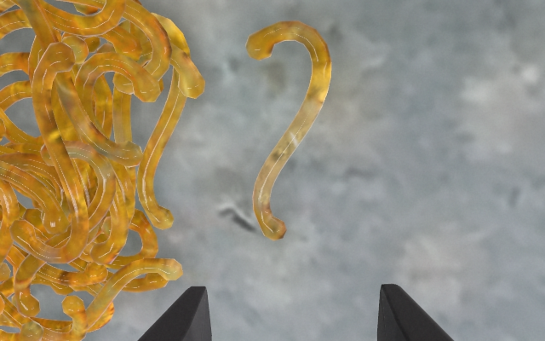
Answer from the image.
Operator: How far does the surface at (x=123, y=158) sit to either side of the jaws?
Robot: left by 4.5 cm
Operator: How far in front of the tool tip does the surface at (x=63, y=329) sit along the gripper's axis, ignoring sideways offset?
Robot: about 7.6 cm
Operator: Left of the end effector or right of it, where's the surface at (x=5, y=241)?
Robot: left
Operator: Which direction and how far sideways to align the fingertips with the surface at (x=63, y=329)?
Robot: left by 7.8 cm
Operator: how much further does the gripper need to advance to be level with the surface at (x=5, y=241)
Robot: about 7.2 cm
Operator: Given the gripper's current pointing direction, how far ahead of the fingertips is the surface at (x=123, y=158)?
Robot: about 6.5 cm
